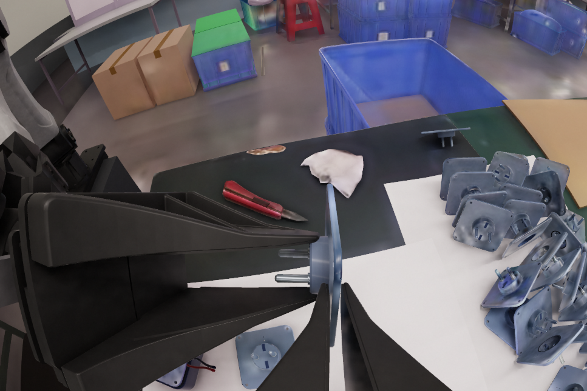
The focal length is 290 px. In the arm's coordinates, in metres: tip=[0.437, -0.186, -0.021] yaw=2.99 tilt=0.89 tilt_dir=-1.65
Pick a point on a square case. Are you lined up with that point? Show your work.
Square case: pixel (194, 364)
Where the gripper would land, going straight down: (334, 304)
Offset right in the picture ≈ -0.146 m
Offset up in the picture ≈ -0.022 m
Picture right, in the arm's axes = (cos(yaw), sin(yaw)) = (cos(2.99), sin(2.99)) = (-0.989, 0.151)
Picture up, in the arm's axes = (-sin(yaw), cos(yaw)) = (-0.151, -0.989)
Move = offset right × picture right + offset up × picture up = -0.146 × (-0.989, 0.151) + (-0.022) × (-0.151, -0.989) = (0.148, 0.000) m
Goal = tip + move = (0.437, -0.186) + (0.148, 0.000) = (0.585, -0.186) m
Distance to move = √(0.148² + 0.000²) = 0.148 m
Lined up (within 0.02 m)? 0.148 ≥ 0.02, so no
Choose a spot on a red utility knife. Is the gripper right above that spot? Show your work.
Red utility knife: pixel (237, 196)
Where the gripper would land, going straight down: (334, 304)
Offset right in the picture ≈ -0.130 m
Offset up in the picture ≈ 0.212 m
Picture right, in the arm's axes = (cos(yaw), sin(yaw)) = (cos(2.99), sin(2.99)) = (-0.989, 0.151)
Picture up, in the arm's axes = (-sin(yaw), cos(yaw)) = (-0.151, -0.989)
Move = offset right × picture right + offset up × picture up = -0.130 × (-0.989, 0.151) + 0.212 × (-0.151, -0.989) = (0.097, -0.229) m
Goal = tip + move = (0.437, -0.186) + (0.097, -0.229) = (0.534, -0.415) m
Distance to move = √(0.097² + (-0.229)²) = 0.249 m
Lined up (within 0.02 m)? 0.249 ≥ 0.02, so no
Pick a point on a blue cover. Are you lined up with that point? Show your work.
Blue cover: pixel (535, 314)
Where the gripper would land, going straight down: (334, 304)
Offset right in the picture ≈ 0.217 m
Offset up in the picture ≈ -0.002 m
Picture right, in the arm's axes = (cos(yaw), sin(yaw)) = (cos(2.99), sin(2.99)) = (-0.989, 0.151)
Picture up, in the arm's axes = (-sin(yaw), cos(yaw)) = (-0.151, -0.989)
Move = offset right × picture right + offset up × picture up = 0.217 × (-0.989, 0.151) + (-0.002) × (-0.151, -0.989) = (-0.214, 0.035) m
Goal = tip + move = (0.437, -0.186) + (-0.214, 0.035) = (0.223, -0.151) m
Distance to move = √((-0.214)² + 0.035²) = 0.217 m
Lined up (within 0.02 m)? 0.217 ≥ 0.02, so no
